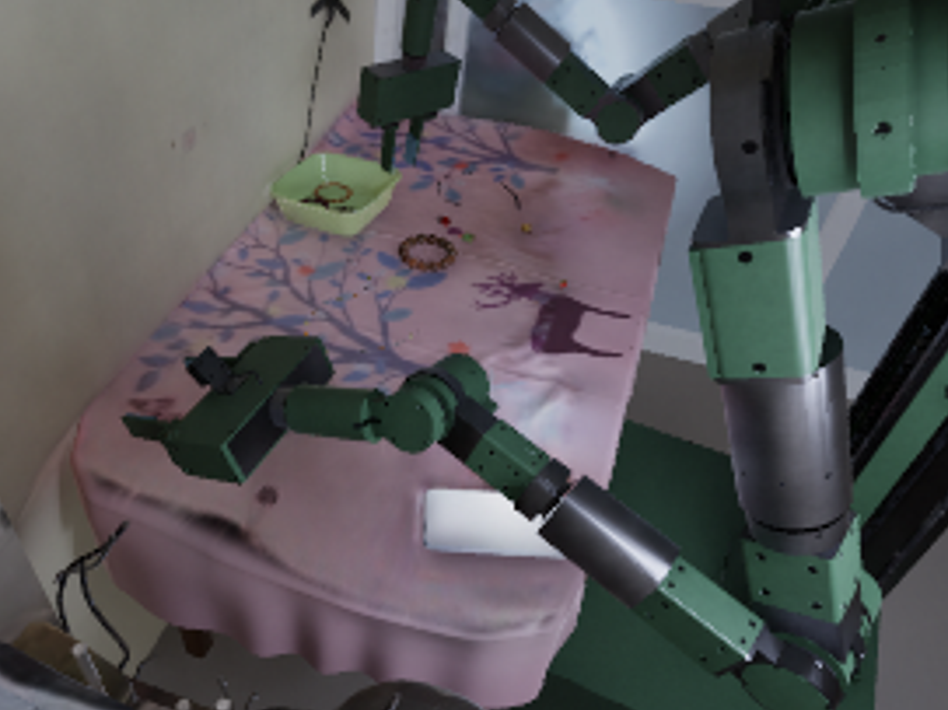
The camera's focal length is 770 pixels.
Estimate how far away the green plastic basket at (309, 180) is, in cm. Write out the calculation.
Physical size ≈ 18.0 cm
Edge pixels: (283, 177), (384, 206)
Apparent size = √((384 - 283)² + (206 - 177)²) = 105 px
Depth = focal length × physical size / apparent size = 770 × 18.0 / 105 = 132.0 cm
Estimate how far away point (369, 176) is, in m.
1.321
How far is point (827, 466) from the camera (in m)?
0.456
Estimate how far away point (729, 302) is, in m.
0.415
